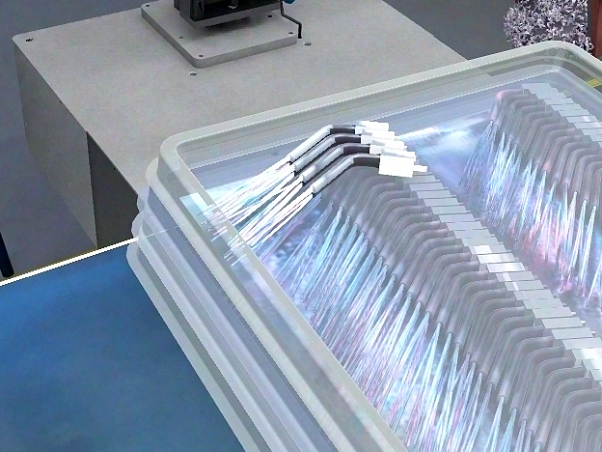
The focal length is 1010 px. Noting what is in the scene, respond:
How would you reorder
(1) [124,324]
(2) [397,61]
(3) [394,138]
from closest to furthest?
(1) [124,324], (3) [394,138], (2) [397,61]

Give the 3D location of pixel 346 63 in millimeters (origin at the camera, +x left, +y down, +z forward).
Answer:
(-66, -233, 1442)

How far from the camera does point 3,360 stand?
0.494 m

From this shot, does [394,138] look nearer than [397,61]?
Yes

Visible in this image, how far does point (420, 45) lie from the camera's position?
4.898 feet

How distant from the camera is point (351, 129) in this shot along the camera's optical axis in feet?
1.840

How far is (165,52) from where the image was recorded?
1441mm

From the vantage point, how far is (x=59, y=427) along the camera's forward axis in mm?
464

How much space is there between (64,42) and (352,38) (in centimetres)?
42.1

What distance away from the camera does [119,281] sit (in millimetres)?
542

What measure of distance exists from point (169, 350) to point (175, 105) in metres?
0.862

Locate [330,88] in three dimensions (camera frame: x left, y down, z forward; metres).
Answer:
(-0.040, -0.189, 1.385)

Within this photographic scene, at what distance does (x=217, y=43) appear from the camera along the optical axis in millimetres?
1437

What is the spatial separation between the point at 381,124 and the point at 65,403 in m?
0.224

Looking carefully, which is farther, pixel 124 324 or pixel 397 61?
pixel 397 61

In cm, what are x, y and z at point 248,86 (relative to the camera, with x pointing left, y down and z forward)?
(7.2, -19.1, 137.9)

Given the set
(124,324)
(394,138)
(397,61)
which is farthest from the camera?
(397,61)

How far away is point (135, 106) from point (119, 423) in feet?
2.961

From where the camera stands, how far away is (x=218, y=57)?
1415 mm

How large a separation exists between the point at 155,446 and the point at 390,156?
0.632 ft

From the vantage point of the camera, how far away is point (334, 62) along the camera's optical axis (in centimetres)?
144.2

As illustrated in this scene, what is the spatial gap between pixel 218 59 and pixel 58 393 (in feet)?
3.241
